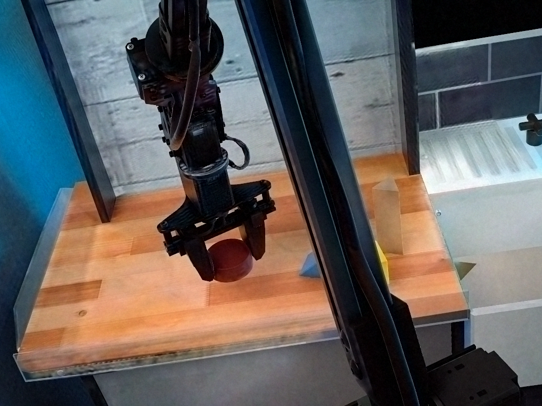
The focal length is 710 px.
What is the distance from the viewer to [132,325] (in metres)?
0.64

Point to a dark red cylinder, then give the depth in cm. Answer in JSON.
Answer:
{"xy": [227, 254], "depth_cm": 61.9}

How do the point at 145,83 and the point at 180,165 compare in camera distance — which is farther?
the point at 180,165

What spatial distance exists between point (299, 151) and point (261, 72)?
3.3 centimetres

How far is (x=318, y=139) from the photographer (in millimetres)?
260

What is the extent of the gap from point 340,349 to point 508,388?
0.35 meters

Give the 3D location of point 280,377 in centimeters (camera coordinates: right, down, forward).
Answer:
(0.9, 16.2, 65.5)

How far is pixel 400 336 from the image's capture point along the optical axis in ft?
0.92

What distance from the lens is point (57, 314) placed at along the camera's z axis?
0.67 m

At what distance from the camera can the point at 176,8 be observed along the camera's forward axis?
386 millimetres

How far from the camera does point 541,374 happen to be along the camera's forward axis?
631 millimetres

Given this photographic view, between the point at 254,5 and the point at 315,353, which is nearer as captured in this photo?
the point at 254,5

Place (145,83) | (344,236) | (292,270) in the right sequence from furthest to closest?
1. (292,270)
2. (145,83)
3. (344,236)

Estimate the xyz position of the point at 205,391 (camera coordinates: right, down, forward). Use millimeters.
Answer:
(-61, 176, 663)

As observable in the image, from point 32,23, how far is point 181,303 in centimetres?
29.0

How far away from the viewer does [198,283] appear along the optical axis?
66.8cm

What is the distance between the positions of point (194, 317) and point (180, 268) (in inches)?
2.81

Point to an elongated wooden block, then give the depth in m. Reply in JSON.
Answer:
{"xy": [380, 192], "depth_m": 0.617}

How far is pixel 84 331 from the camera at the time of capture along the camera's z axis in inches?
25.31
